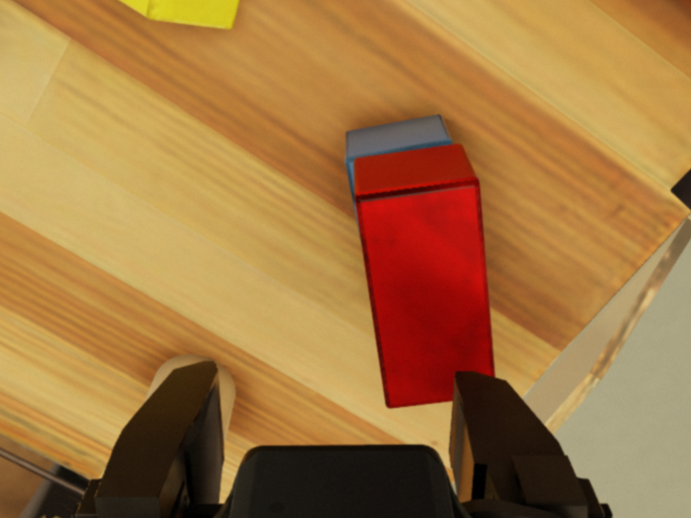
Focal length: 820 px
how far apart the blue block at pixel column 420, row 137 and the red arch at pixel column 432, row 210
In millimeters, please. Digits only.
37
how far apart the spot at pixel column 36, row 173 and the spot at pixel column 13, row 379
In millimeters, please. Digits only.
76
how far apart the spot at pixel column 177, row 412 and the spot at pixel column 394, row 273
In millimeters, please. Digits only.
65
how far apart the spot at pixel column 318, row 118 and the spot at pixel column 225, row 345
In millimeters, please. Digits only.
83
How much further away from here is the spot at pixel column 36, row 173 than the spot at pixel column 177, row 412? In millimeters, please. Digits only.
89
